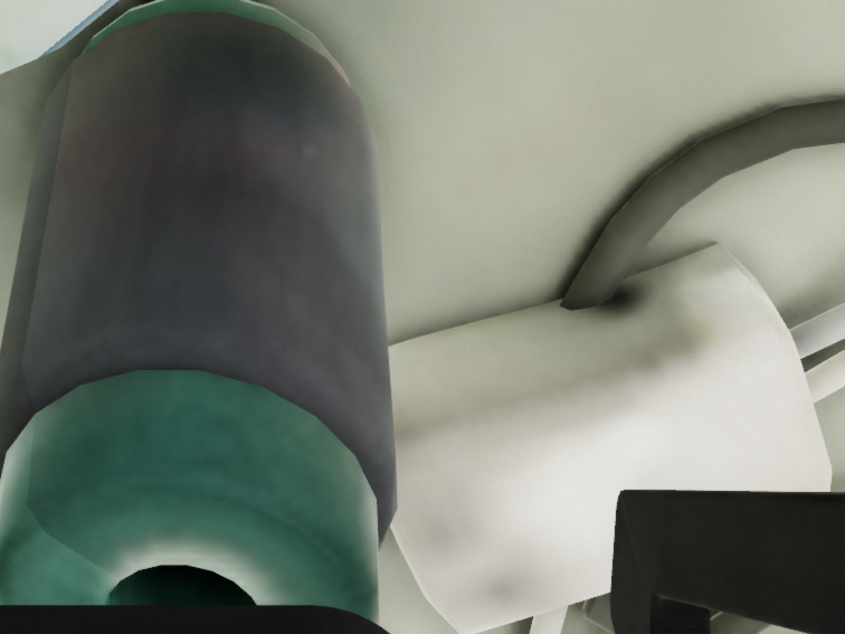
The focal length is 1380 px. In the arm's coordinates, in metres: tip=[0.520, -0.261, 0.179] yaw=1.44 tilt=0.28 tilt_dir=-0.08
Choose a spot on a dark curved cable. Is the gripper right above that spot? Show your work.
Dark curved cable: at (634, 215)
Where the gripper would land: (251, 168)
Gap right in the image ≈ 0.064 m
Gap up in the image ≈ -0.007 m
Image right, in the arm's axes = (cos(yaw), sin(yaw)) = (cos(1.44), sin(1.44)) = (0.130, 0.991)
Image up, in the arm's axes = (-sin(yaw), cos(yaw)) = (-0.991, 0.130)
Move = gap right × image right + gap up × image up = 0.064 × (0.130, 0.991) + (-0.007) × (-0.991, 0.130) = (0.015, 0.063) m
Goal = tip + move = (0.520, -0.261) + (0.015, 0.063) = (0.535, -0.198) m
Length of the move = √(0.015² + 0.063²) = 0.065 m
Lined up (within 0.02 m)? 0.065 ≥ 0.02, so no
